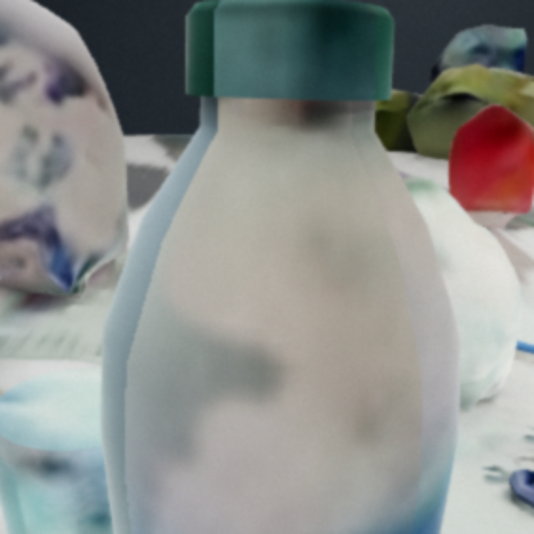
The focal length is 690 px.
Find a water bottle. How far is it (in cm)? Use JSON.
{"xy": [245, 372], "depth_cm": 9.6}
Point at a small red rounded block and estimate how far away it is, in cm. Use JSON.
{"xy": [485, 169], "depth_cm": 81.1}
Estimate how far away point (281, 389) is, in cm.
9.6
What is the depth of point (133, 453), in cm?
10.9
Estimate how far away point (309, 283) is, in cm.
9.6
